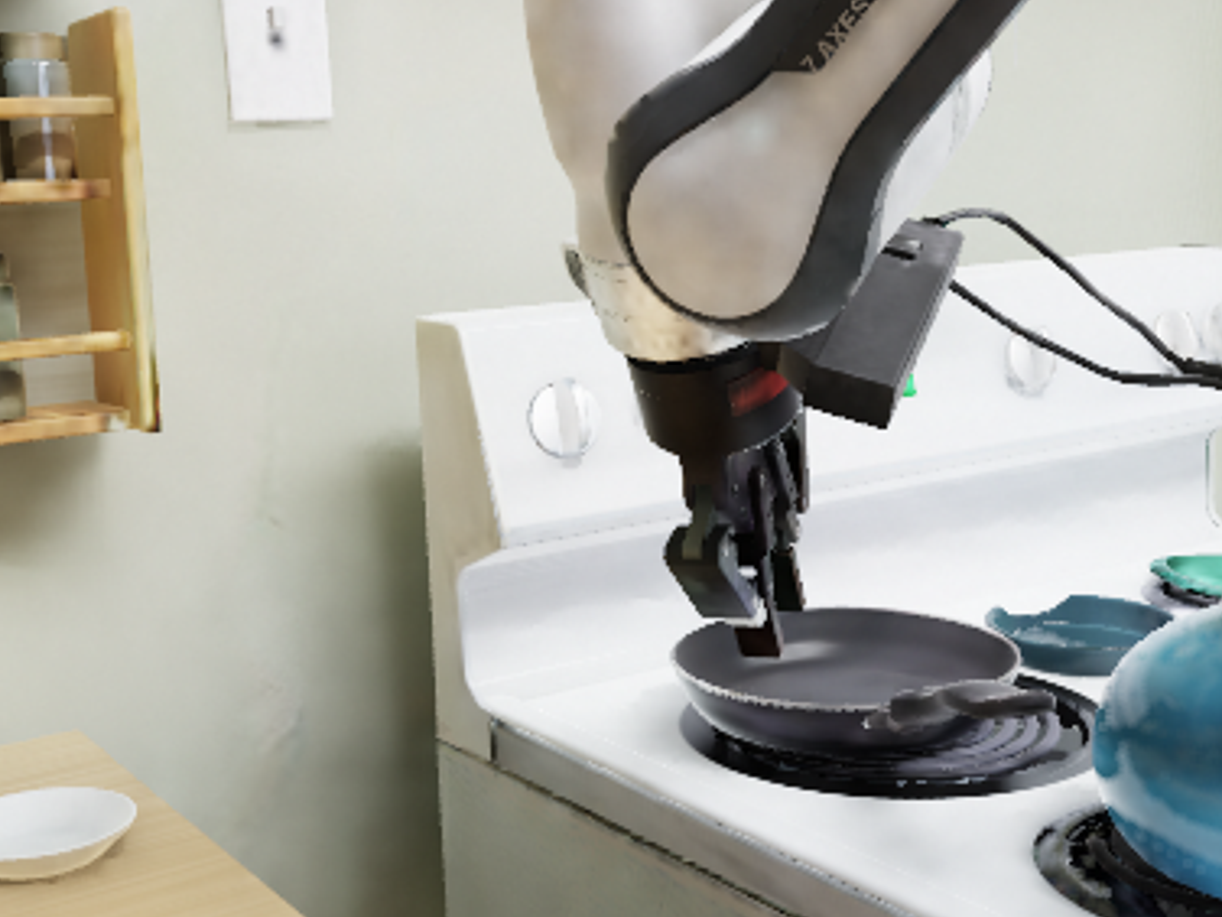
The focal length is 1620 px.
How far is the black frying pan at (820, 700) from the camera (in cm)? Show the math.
Physical size ≈ 18.3 cm
Edges: (679, 679), (1014, 679)
Apparent size = 1014 - 679 = 335 px
Depth = focal length × physical size / apparent size = 1620 × 18.3 / 335 = 88.5 cm
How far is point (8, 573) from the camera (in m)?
0.986
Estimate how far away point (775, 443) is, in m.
0.760
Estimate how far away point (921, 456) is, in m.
1.134
